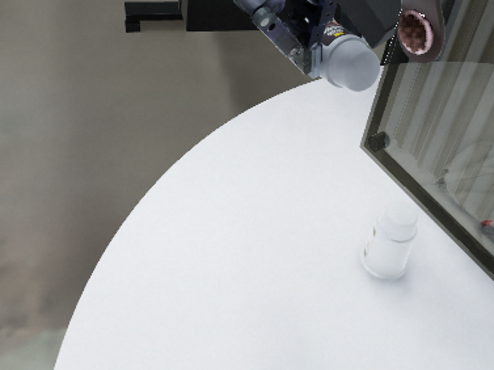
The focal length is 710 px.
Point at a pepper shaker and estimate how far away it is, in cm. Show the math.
Pixel: (343, 58)
Edge pixels: (329, 82), (361, 38)
Size in pixels = √((361 − 329)² + (82 − 38)²) = 54 px
Physical size ≈ 3.7 cm
Distance from the camera = focal length × physical size ÷ size in pixels = 710 × 3.7 ÷ 54 = 48.6 cm
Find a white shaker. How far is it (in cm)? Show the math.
Pixel: (387, 248)
Edge pixels: (372, 230), (409, 249)
Size in pixels = √((409 − 372)² + (249 − 230)²) = 42 px
Physical size ≈ 3.7 cm
Distance from the camera = focal length × physical size ÷ size in pixels = 710 × 3.7 ÷ 42 = 62.5 cm
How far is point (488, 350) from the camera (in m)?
0.601
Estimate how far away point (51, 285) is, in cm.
137.0
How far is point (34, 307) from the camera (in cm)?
133.1
